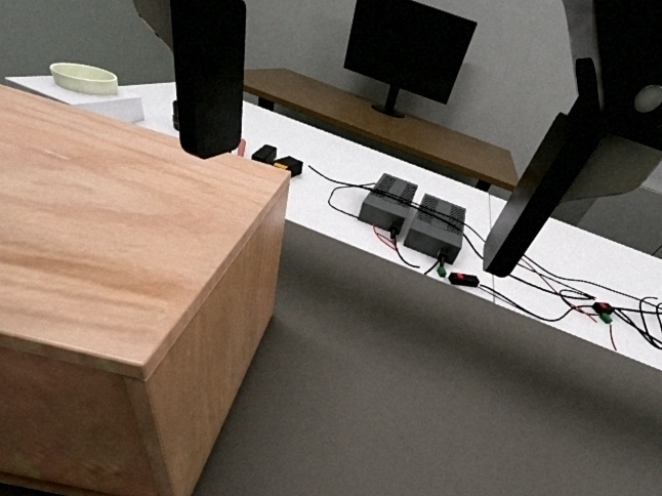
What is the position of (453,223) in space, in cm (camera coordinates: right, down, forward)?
(29.6, -4.0, 77.6)

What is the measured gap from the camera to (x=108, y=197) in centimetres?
25.3

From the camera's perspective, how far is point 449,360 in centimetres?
46.1

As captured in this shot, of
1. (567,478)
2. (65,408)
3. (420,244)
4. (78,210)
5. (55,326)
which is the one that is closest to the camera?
(55,326)

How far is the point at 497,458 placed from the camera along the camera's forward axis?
1.111ft

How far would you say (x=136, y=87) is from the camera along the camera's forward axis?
1.24 metres

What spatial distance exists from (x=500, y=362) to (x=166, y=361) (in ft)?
1.60

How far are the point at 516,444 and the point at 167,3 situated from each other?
1.597 feet

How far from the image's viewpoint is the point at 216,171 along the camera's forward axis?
1.073 feet

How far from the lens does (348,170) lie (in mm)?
1062

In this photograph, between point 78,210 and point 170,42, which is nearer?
point 170,42

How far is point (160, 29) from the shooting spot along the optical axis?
96 mm

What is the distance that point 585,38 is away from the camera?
6.7cm

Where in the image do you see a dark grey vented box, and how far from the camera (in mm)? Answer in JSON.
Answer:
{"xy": [423, 235], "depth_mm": 708}

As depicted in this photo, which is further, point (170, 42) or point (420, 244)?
point (420, 244)

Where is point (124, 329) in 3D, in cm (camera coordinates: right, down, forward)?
(-9.4, 4.2, 16.0)

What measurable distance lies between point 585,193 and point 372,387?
37.7 centimetres

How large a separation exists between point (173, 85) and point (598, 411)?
1.54 m
